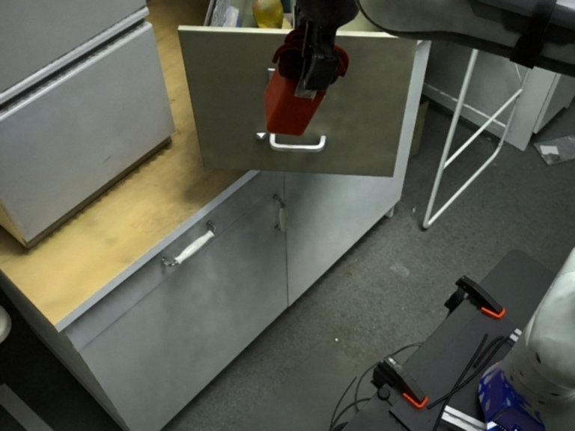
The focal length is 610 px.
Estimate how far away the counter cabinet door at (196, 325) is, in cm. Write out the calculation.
Real span ≈ 60.5 cm
Endpoints: (107, 398), (285, 253)
Span in pixels = √((285 - 107)² + (398 - 253)²) = 230 px
Depth = focal length · real span / span in pixels = 610 · 60.5 / 230 = 160.5 cm
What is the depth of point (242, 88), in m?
0.975
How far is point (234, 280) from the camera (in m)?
1.590
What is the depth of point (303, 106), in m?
0.805
